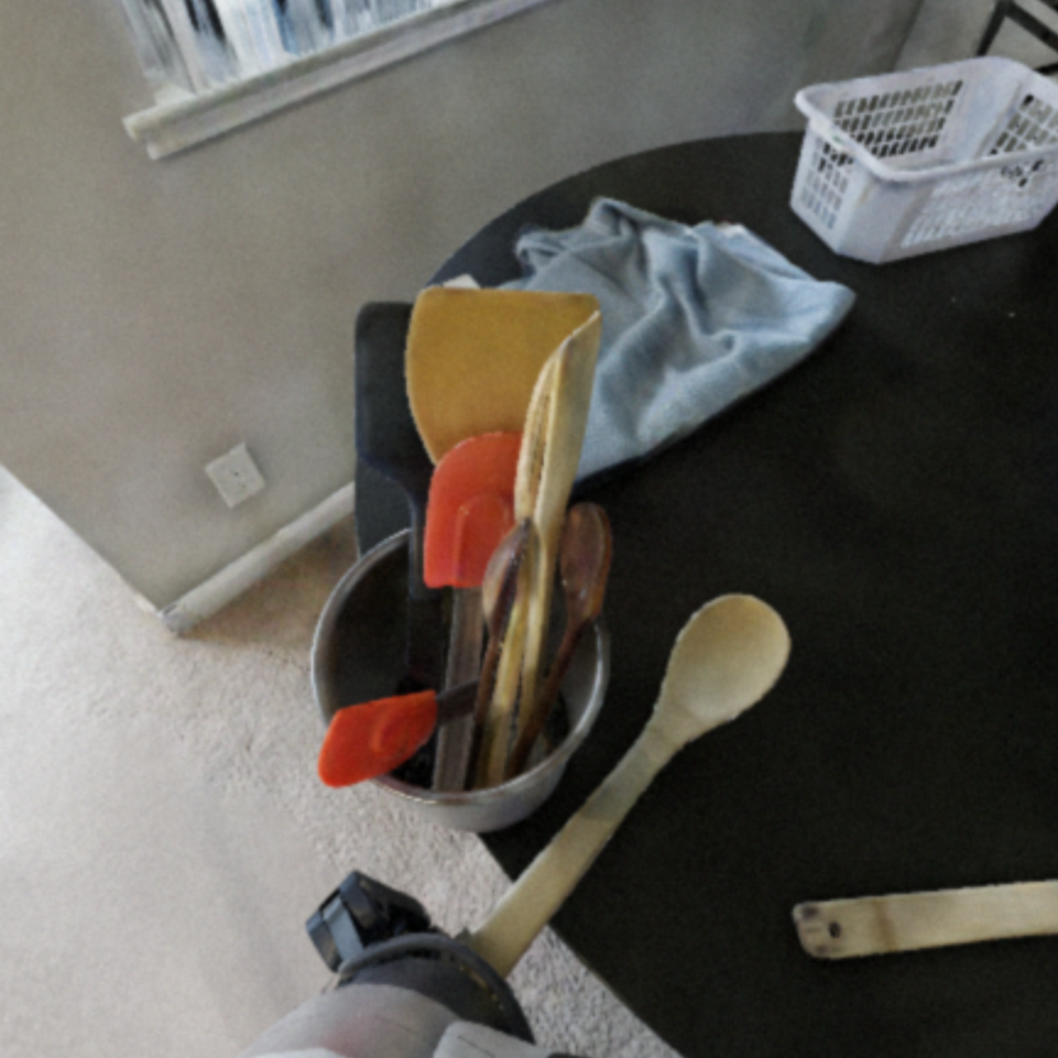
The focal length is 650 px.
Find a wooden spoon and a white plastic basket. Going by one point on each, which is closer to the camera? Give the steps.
Wooden spoon: pixel (755, 642), depth ≈ 41.1 cm
White plastic basket: pixel (909, 219), depth ≈ 67.0 cm
Compare the depths: 41.1 < 67.0
Closer: wooden spoon
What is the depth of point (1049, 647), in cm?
46.5
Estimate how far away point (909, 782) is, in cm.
41.8
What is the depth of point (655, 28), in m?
1.190
